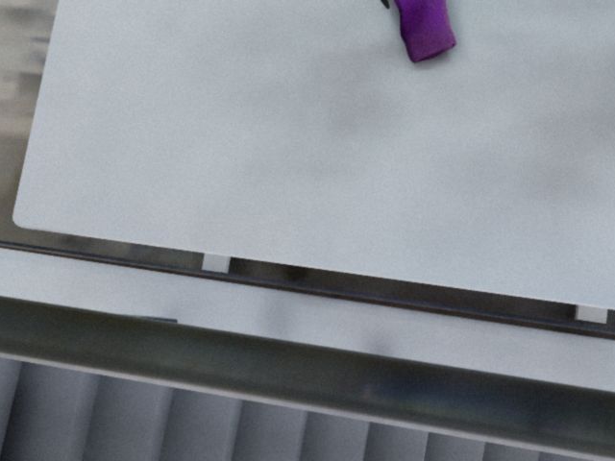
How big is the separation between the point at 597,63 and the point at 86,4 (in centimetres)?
84.6

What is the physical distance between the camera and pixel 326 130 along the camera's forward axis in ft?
3.691

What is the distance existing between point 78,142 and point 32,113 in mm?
1030

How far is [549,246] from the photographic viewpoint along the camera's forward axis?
103.9 cm

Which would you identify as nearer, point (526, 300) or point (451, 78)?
point (451, 78)

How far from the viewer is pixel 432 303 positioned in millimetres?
1752

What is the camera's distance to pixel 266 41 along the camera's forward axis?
3.824 ft

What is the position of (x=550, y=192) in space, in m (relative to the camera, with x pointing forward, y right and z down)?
(1.051, 0.358, -0.056)

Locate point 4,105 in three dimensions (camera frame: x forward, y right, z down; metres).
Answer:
(2.130, -0.908, -0.376)

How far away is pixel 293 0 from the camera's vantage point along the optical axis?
116.9cm

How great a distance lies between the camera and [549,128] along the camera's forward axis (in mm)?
1066

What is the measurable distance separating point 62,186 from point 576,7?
867 mm

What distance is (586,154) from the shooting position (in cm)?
105.0

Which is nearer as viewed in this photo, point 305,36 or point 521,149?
point 521,149

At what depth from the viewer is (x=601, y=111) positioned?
1.056 meters

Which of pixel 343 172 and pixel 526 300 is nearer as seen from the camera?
pixel 343 172

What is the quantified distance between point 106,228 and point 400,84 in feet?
1.730
